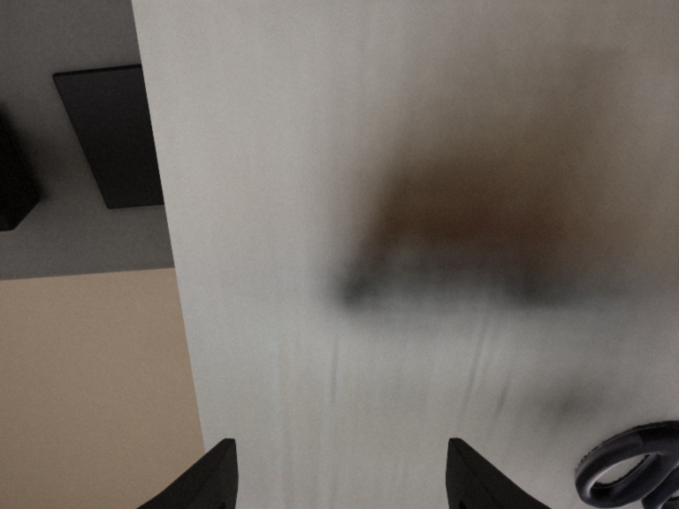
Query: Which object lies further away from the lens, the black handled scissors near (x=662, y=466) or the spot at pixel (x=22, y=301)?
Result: spot at pixel (x=22, y=301)
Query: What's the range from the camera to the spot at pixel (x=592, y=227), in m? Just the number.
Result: 0.157
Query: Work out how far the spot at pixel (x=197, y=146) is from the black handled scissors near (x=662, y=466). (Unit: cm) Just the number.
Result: 20.9
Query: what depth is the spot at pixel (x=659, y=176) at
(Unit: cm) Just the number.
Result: 14.7
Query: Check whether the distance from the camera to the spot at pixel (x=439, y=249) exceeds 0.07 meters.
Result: yep
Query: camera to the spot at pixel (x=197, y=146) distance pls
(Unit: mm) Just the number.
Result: 144
